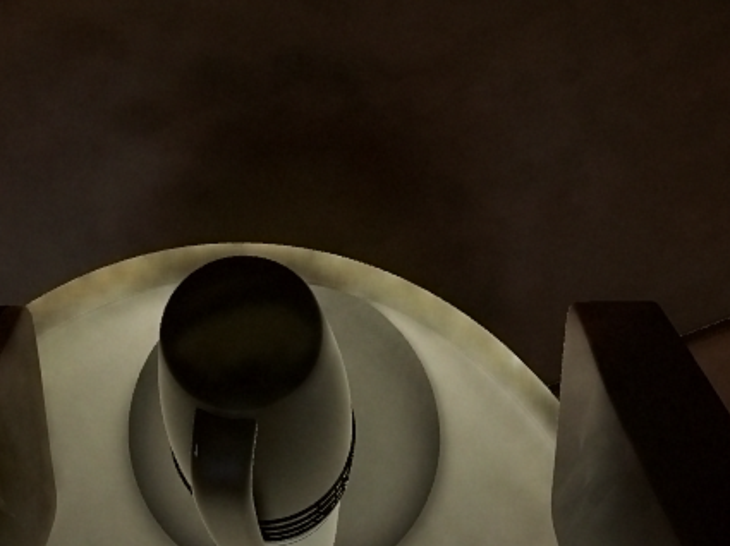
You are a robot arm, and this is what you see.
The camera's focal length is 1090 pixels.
Question: Depth to point (47,364), please.
Answer: 128 millimetres

Question: How much further from the lens than point (584,435) is point (258,84)?
Answer: 132 millimetres

Question: What's the range from the camera to point (723,261)?
Answer: 220 millimetres

Question: Estimate the camera's range to point (234,134).
Answer: 213 millimetres

Question: Determine whether point (332,354) is positioned at a distance of less than 200 millimetres from the camera. Yes or no?
Answer: yes

Question: Report the depth value at point (133,155).
Answer: 213 millimetres

Question: How much distance lies between point (584,435) and point (332,354), point to point?
Answer: 21 millimetres

Question: What's the as-the-crow-flies distance from point (234,134) to point (47,364)?
Answer: 94 millimetres

